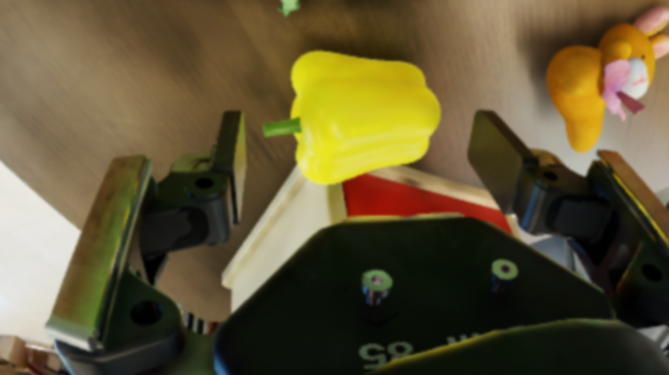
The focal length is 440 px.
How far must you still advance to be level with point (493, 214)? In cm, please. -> Roughly 3.3 centimetres ahead of the tips.
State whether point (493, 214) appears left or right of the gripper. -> Right, I think.
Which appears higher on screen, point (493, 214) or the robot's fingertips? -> In the photo, the robot's fingertips appear higher than point (493, 214).
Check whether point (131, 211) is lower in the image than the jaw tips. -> Yes.
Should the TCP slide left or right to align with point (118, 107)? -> Pretty sure it's left.
